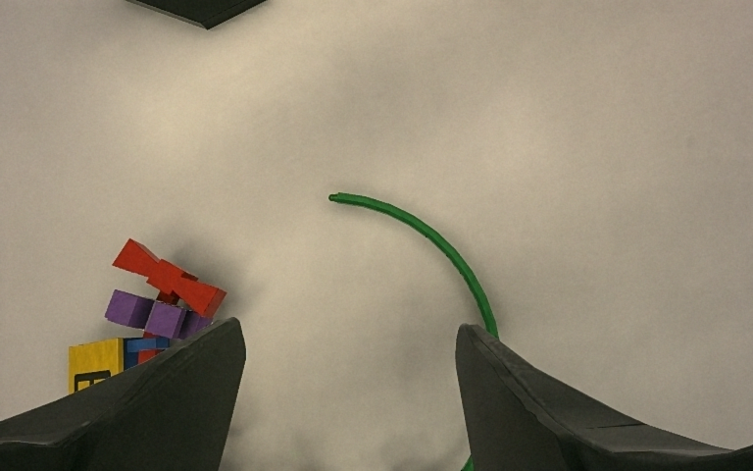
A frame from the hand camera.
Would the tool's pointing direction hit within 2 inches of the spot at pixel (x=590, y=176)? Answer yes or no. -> No
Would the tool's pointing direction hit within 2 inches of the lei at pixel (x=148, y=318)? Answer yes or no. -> No
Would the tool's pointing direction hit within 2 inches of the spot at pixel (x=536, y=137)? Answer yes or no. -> No
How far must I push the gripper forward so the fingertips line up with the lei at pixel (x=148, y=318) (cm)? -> ~5.1 centimeters
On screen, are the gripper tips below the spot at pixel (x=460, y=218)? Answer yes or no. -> Yes
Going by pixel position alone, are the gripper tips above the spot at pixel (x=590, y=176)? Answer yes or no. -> No
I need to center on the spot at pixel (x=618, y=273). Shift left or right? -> Right
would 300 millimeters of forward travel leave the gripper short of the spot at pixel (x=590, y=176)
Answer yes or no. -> No
